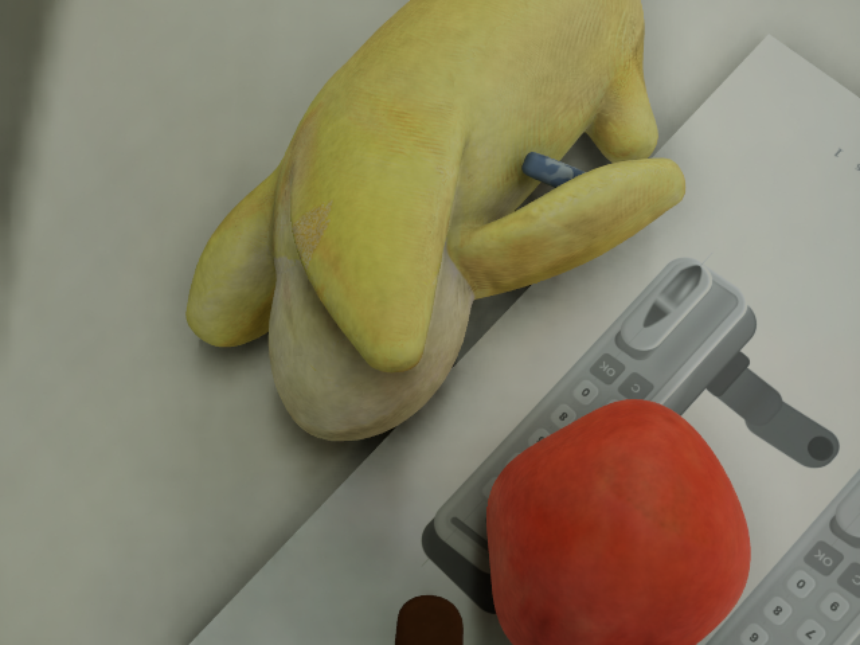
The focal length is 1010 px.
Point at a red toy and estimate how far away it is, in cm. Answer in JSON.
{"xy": [632, 534], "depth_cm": 17.5}
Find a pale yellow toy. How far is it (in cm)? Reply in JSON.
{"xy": [438, 136], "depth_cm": 20.0}
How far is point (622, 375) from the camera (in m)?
0.236
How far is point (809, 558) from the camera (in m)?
0.221
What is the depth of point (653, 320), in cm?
23.9
